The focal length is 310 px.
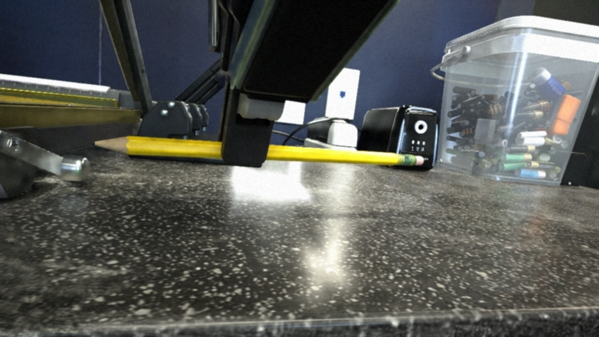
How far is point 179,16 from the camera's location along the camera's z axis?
0.63m

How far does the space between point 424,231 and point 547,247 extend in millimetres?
78

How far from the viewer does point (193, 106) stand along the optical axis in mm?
443

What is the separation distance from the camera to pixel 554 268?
0.554 ft

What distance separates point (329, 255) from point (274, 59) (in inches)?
3.82

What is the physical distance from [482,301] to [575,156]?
1.917 ft

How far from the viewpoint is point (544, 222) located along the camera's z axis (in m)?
0.27

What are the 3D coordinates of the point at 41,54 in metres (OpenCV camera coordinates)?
(-0.485, -0.214, 0.590)

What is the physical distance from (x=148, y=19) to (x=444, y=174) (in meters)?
0.63

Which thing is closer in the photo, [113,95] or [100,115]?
[100,115]

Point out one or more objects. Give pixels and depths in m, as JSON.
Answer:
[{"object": "yellow pencil", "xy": [388, 158], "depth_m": 0.197}]

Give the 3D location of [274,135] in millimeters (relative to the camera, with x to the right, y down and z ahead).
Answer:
(-56, -75, 707)

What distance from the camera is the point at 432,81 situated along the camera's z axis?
76.4 centimetres

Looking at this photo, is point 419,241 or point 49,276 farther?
point 419,241

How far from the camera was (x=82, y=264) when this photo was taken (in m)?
0.12

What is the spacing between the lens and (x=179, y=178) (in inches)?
10.90

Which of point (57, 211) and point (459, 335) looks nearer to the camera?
point (459, 335)

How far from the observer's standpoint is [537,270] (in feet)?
0.54
